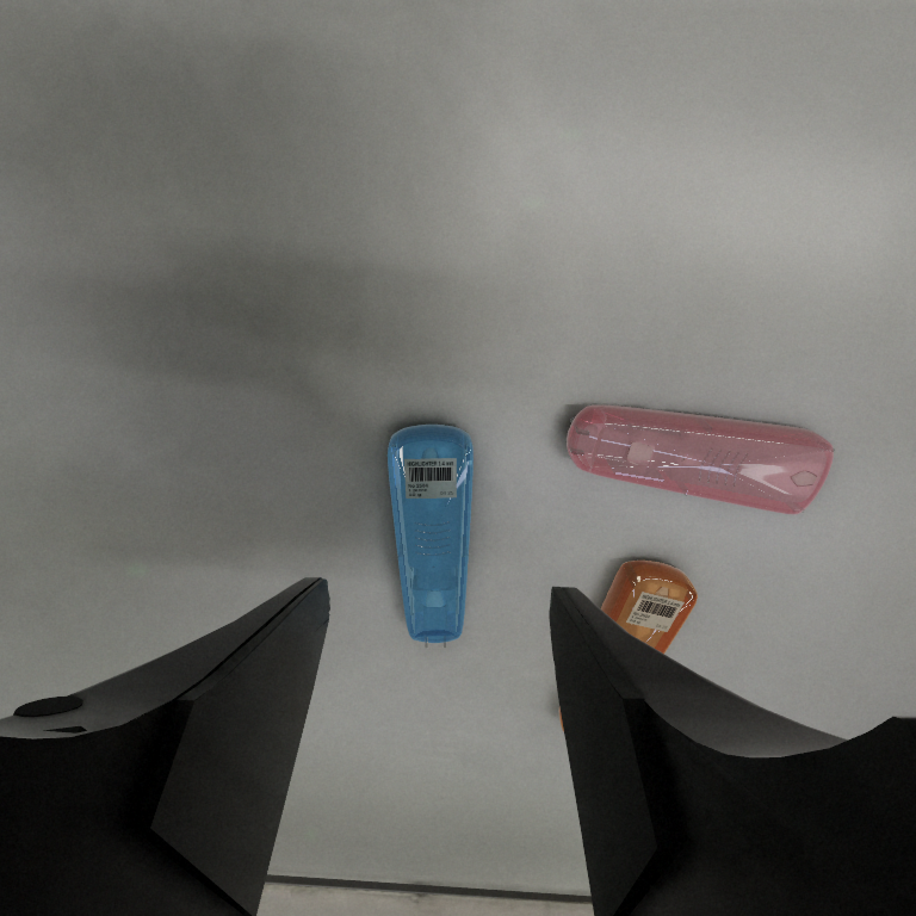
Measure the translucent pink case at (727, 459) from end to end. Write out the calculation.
Real size ≈ 7.8 cm
Edges: (600, 439), (827, 476)
Size in the image = √((827 - 600)² + (476 - 439)²) = 230 px
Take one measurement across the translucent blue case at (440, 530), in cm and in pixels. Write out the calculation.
Real size ≈ 2.6 cm
Edges: (394, 530), (469, 530)
Size in the image = 469 - 394 = 75 px
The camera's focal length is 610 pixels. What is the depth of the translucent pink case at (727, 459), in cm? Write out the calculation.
Distance from the camera = focal length × real size / size in the image = 610 × 7.8 / 230 = 20.7 cm
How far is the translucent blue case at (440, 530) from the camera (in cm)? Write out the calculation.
Distance from the camera = focal length × real size / size in the image = 610 × 2.6 / 75 = 21.1 cm
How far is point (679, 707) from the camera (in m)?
0.078
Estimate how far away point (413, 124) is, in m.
0.168
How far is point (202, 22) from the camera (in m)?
0.158
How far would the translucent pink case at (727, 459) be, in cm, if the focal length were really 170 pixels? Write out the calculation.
Distance from the camera = focal length × real size / size in the image = 170 × 7.8 / 230 = 5.8 cm
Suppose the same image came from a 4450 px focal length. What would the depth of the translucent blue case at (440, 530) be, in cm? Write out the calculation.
Distance from the camera = focal length × real size / size in the image = 4450 × 2.6 / 75 = 154.3 cm
